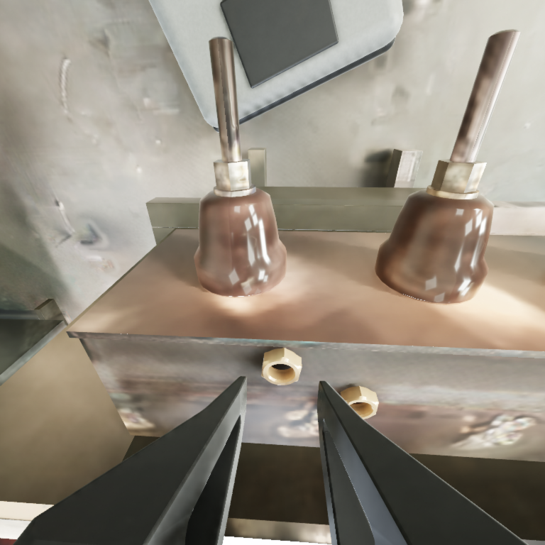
- Figure out whether the spot at (494, 458) or the beige hexagonal nut at (280, 355) is nearer the camera. Answer in a sentence.
- The beige hexagonal nut at (280, 355) is closest.
- Compute the depth of the spot at (248, 518) in camera coordinates. Tell me briefly.
- Estimated at 12.7 centimetres.
- Does the spot at (514, 250) sit beyond the 40 centimetres mark from the camera? (Y/N)
- N
- Which one is farther, camera-wise: the spot at (302, 54) or the spot at (344, 317)? Answer in a sentence.
- The spot at (302, 54) is deeper.
- How far away from the viewer does the spot at (234, 538) sit? Answer in a sentence.
- The depth is 9.2 centimetres.
- I'm wondering how far the beige hexagonal nut at (280, 355) is from the spot at (395, 24). Tell me briefly.
- 70.8 centimetres
- How far would I have to move to get from the spot at (514, 250) to the spot at (494, 458) in a straight line? Answer in a sentence.
- That's roughly 13.8 centimetres.
